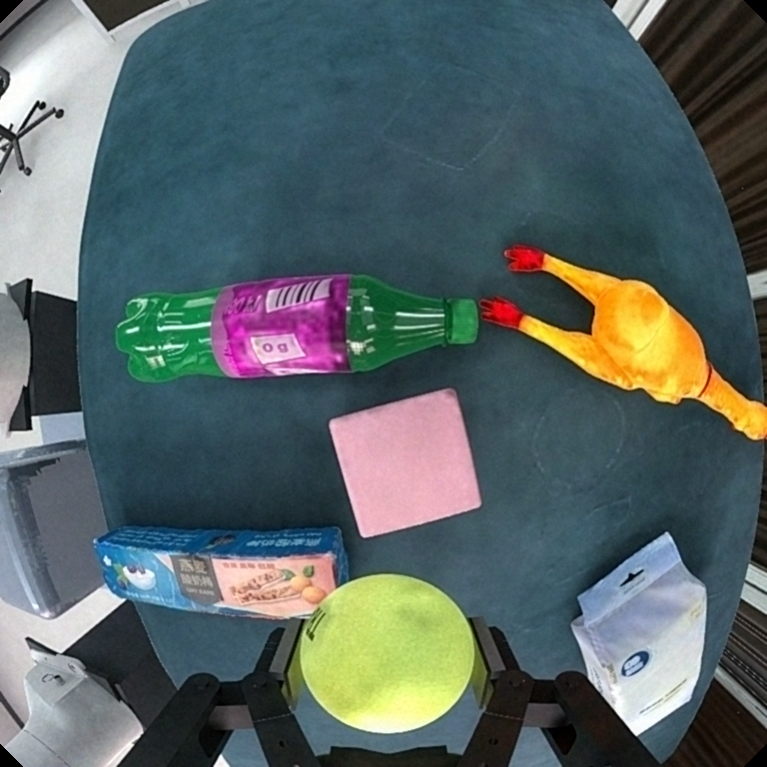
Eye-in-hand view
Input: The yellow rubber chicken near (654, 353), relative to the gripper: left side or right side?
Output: Right, I think.
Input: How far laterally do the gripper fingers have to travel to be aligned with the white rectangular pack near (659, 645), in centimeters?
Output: Around 22.3 centimeters to the right.
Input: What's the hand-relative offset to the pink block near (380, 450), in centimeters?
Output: The pink block near (380, 450) is 0.3 centimeters to the left, 7.1 centimeters up and 6.1 centimeters forward.
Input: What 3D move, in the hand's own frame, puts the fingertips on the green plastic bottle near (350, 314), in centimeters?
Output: I'd say 2.0 centimeters to the left, 14.4 centimeters up and 6.9 centimeters forward.
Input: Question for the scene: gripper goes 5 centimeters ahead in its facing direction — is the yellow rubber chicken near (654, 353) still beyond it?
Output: yes
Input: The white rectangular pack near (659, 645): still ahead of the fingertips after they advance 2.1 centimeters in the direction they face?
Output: yes
